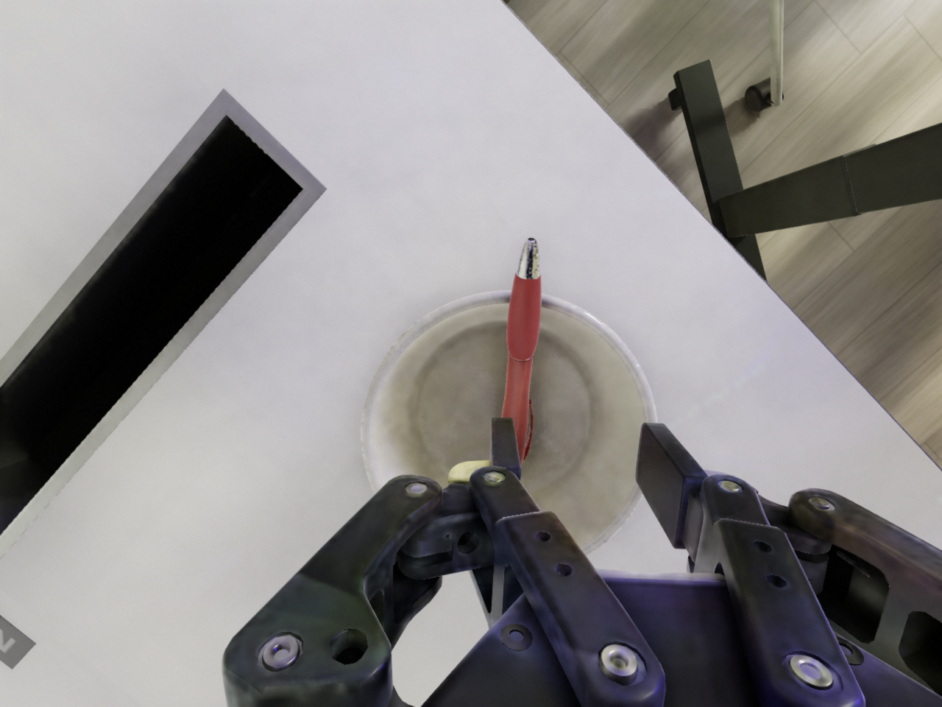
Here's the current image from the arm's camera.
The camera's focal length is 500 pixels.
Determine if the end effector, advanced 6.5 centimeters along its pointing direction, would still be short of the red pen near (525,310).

No.

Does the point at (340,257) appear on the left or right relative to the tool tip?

left

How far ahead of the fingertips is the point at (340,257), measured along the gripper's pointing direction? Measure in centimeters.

11.4

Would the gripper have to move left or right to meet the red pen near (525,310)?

left

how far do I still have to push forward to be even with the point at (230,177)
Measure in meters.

0.163

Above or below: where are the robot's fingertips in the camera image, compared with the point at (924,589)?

Above.

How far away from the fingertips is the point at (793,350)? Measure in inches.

6.9

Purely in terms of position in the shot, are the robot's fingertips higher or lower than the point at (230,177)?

Lower.

